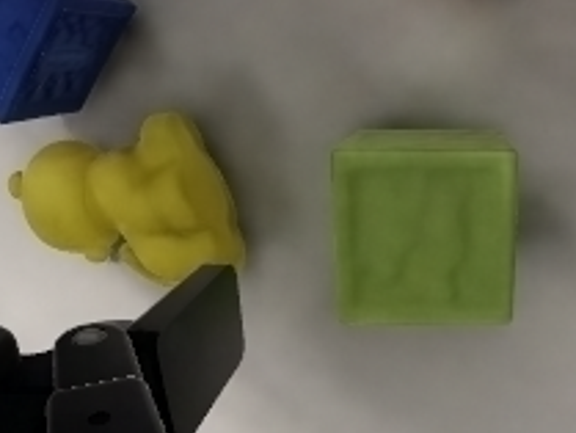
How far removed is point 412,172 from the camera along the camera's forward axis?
0.162m

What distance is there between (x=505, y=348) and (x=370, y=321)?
8.3 centimetres

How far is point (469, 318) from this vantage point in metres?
0.168

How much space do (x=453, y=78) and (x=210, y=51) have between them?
0.095 meters

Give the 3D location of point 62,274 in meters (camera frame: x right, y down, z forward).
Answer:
(-0.109, 0.029, 0.268)

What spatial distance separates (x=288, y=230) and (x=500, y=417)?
0.122 metres

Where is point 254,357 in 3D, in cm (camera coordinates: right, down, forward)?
(-1.6, 6.1, 25.2)

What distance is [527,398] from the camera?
22.8cm

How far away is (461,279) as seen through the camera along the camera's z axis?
0.167m

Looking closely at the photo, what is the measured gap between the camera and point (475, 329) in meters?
0.225

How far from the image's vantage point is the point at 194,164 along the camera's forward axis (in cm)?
21.5

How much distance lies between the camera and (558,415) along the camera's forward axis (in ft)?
0.744

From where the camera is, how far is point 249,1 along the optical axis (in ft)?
0.707

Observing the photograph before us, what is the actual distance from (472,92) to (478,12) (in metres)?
0.030
